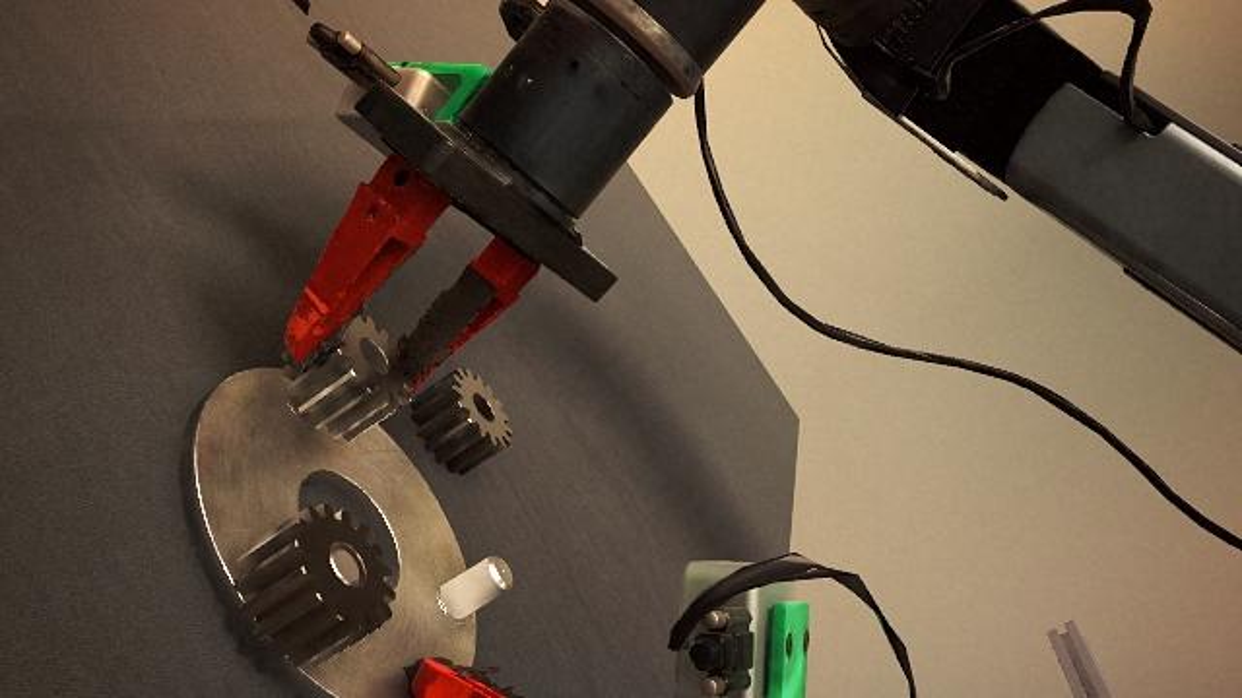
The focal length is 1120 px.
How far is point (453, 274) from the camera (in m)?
0.64
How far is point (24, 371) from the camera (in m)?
0.32
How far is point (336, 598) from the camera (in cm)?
32.1
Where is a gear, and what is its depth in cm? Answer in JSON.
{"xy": [313, 592], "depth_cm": 31.7}
